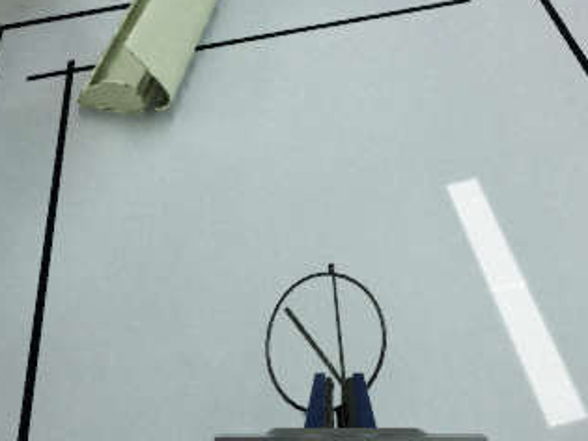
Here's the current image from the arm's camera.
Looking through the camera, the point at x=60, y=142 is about 378mm away.
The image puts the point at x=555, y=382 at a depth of 238mm.
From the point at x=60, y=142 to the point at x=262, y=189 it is 175mm.
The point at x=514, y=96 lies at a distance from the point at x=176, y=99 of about 276mm.
